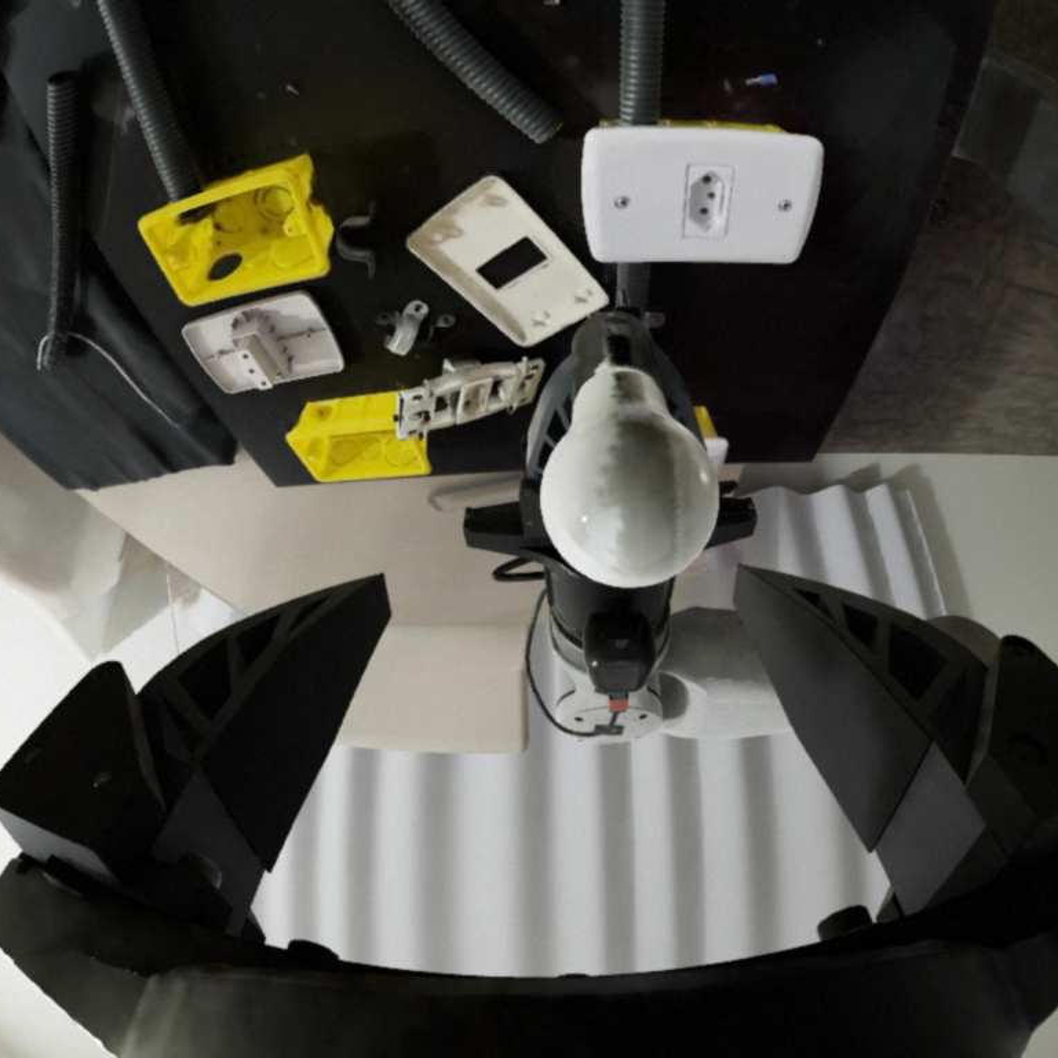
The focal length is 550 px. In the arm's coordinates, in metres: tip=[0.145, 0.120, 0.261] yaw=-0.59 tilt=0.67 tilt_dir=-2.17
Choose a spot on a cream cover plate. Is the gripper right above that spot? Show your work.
Cream cover plate: at (558, 298)
Spot straight below the gripper: (553, 150)
Gap right in the picture ≈ 0.001 m
Gap up in the picture ≈ -0.106 m
Picture right, in the arm's axes = (cos(yaw), sin(yaw)) = (cos(-0.59), sin(-0.59)) = (0.831, -0.556)
Picture up, in the arm's axes = (-sin(yaw), cos(yaw)) = (0.556, 0.831)
Move = gap right × picture right + gap up × picture up = 0.001 × (0.831, -0.556) + (-0.106) × (0.556, 0.831) = (-0.058, -0.089) m
Goal = tip + move = (0.145, 0.120) + (-0.058, -0.089) = (0.087, 0.031) m
Length of the move = √((-0.058)² + (-0.089)²) = 0.106 m
Lined up (within 0.02 m)? 0.106 ≥ 0.02, so no
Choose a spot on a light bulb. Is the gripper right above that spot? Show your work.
Light bulb: at (648, 469)
Spot straight below the gripper: (553, 150)
Gap right in the picture ≈ 0.025 m
Gap up in the picture ≈ -0.006 m
Picture right, in the arm's axes = (cos(yaw), sin(yaw)) = (cos(-0.59), sin(-0.59)) = (0.831, -0.556)
Picture up, in the arm's axes = (-sin(yaw), cos(yaw)) = (0.556, 0.831)
Move = gap right × picture right + gap up × picture up = 0.025 × (0.831, -0.556) + (-0.006) × (0.556, 0.831) = (0.017, -0.019) m
Goal = tip + move = (0.145, 0.120) + (0.017, -0.019) = (0.162, 0.101) m
Length of the move = √(0.017² + (-0.019)²) = 0.025 m
Lined up (within 0.02 m)? 0.025 ≥ 0.02, so no
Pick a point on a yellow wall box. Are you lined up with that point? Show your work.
Yellow wall box: at (266, 226)
Spot straight below the gripper: (553, 150)
Gap right in the picture ≈ -0.178 m
Gap up in the picture ≈ -0.027 m
Picture right, in the arm's axes = (cos(yaw), sin(yaw)) = (cos(-0.59), sin(-0.59)) = (0.831, -0.556)
Picture up, in the arm's axes = (-sin(yaw), cos(yaw)) = (0.556, 0.831)
Move = gap right × picture right + gap up × picture up = -0.178 × (0.831, -0.556) + (-0.027) × (0.556, 0.831) = (-0.163, 0.077) m
Goal = tip + move = (0.145, 0.120) + (-0.163, 0.077) = (-0.018, 0.197) m
Length of the move = √((-0.163)² + 0.077²) = 0.180 m
Lined up (within 0.02 m)? 0.180 ≥ 0.02, so no
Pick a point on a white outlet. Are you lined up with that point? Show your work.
White outlet: at (631, 172)
Spot straight below the gripper: (553, 150)
Gap right in the picture ≈ 0.036 m
Gap up in the picture ≈ 0.010 m, after correcting for the viewing angle (in raw pixels, the point is below the landing spot)
Picture right, in the arm's axes = (cos(yaw), sin(yaw)) = (cos(-0.59), sin(-0.59)) = (0.831, -0.556)
Picture up, in the arm's axes = (-sin(yaw), cos(yaw)) = (0.556, 0.831)
Move = gap right × picture right + gap up × picture up = 0.036 × (0.831, -0.556) + 0.010 × (0.556, 0.831) = (0.035, -0.012) m
Goal = tip + move = (0.145, 0.120) + (0.035, -0.012) = (0.180, 0.108) m
Length of the move = √(0.035² + (-0.012)²) = 0.037 m
Lined up (within 0.02 m)? 0.037 ≥ 0.02, so no
